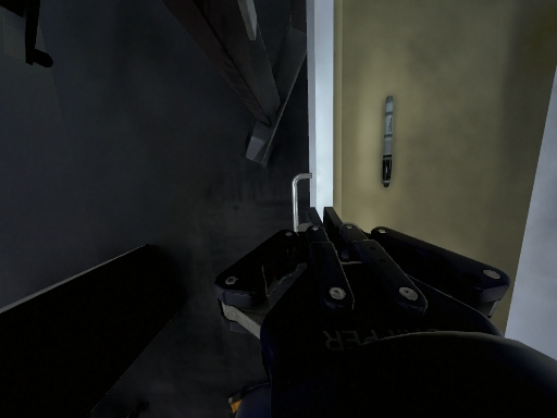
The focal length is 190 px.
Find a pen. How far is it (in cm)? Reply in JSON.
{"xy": [388, 150], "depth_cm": 29.2}
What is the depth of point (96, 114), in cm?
93.0
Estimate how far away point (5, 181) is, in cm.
105.6
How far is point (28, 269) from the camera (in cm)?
115.8
